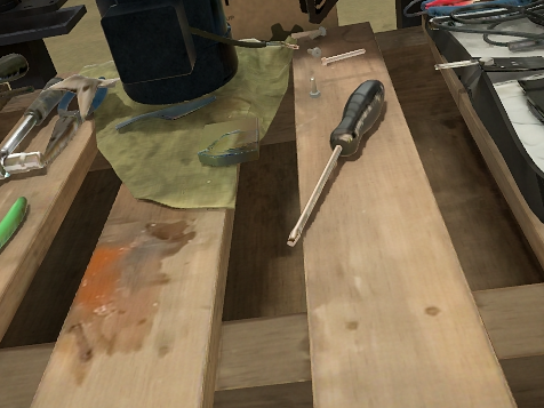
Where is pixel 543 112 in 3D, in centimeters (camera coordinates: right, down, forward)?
(19.8, -6.7, 41.4)

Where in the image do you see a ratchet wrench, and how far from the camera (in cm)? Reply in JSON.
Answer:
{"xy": [5, 160], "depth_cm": 51.8}

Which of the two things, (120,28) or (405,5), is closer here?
(120,28)

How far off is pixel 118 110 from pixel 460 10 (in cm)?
36.8

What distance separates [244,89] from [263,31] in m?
0.396

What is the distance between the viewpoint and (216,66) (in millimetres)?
578

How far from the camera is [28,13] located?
2.741 feet

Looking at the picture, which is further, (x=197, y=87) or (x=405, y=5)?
(x=405, y=5)

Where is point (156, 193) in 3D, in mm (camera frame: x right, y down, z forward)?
(-91, -9, 460)

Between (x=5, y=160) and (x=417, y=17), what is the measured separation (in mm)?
613

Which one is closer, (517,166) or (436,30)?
(517,166)

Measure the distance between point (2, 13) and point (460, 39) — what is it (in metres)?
0.647

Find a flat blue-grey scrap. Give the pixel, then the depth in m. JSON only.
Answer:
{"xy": [182, 112], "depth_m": 0.554}

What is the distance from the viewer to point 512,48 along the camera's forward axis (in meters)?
0.519

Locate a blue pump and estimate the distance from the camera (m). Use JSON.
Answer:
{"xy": [178, 60], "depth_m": 0.517}

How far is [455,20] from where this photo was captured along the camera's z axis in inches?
22.18

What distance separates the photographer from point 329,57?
60.8cm

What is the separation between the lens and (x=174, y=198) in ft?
1.478

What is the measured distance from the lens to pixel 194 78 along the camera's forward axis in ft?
1.866

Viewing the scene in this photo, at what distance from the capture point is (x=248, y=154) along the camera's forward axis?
46.7 cm
